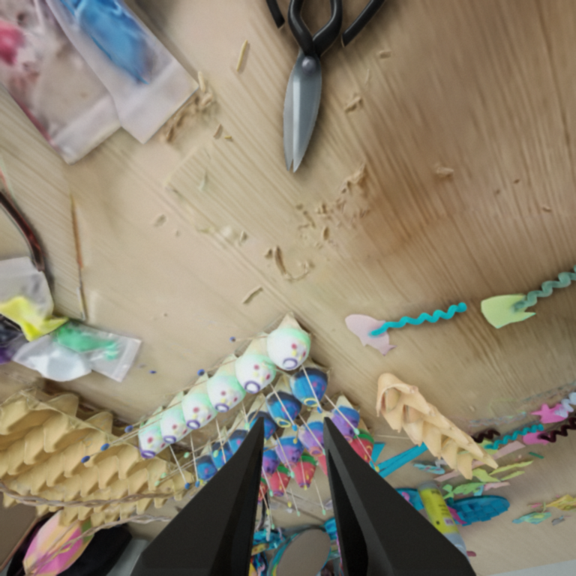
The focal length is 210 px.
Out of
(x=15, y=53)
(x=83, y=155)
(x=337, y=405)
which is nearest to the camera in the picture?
(x=15, y=53)

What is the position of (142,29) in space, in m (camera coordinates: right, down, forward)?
(-0.078, -0.139, 0.111)

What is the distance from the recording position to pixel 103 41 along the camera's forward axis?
0.108 m

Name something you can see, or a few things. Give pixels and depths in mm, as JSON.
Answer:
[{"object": "small plastic bag", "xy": [82, 338], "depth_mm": 213}, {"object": "tan egg carton strip", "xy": [436, 431], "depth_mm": 288}]

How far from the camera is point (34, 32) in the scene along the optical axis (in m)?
0.110

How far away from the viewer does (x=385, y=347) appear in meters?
0.238

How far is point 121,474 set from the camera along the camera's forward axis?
0.285 meters

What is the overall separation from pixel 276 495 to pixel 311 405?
0.737ft

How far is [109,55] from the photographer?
11.4 cm

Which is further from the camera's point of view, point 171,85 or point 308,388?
point 308,388

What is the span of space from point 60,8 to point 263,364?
0.259 m

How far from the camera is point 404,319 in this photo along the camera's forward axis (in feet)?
0.695

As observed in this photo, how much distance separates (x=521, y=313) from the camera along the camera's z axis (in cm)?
22.0

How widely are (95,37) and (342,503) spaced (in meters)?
0.260

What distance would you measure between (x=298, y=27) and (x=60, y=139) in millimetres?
164

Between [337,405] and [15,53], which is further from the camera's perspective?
[337,405]

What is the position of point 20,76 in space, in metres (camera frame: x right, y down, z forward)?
(-0.151, -0.119, 0.116)

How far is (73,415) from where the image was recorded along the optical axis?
253mm
